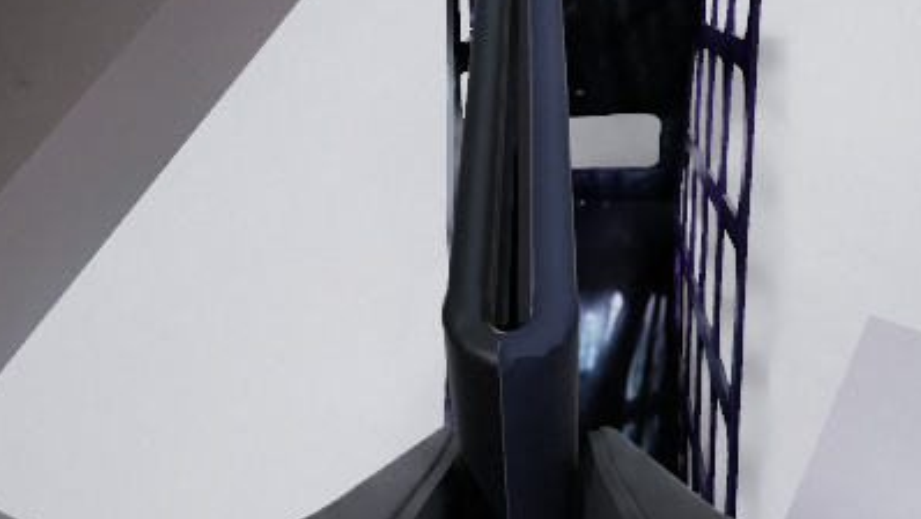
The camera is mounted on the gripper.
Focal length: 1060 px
What is the remaining forward travel for the fingers to reach point (x=114, y=274) (m)? Tell me briefly.
Answer:
Something like 0.281 m.
Are the gripper fingertips closer than 0.056 m to the black notebook? (Y/N)
Answer:
Y
Is the gripper to the left of point (x=114, y=274) in the image? (Y/N)
Answer:
N
From the tips of the fingers, how far forward along the approach axis is point (x=646, y=79) (m)? Tell me briefly.
Answer:
0.287 m or so.
Relative to the gripper, is point (x=646, y=79) on the left? (Y/N)
Answer:
N
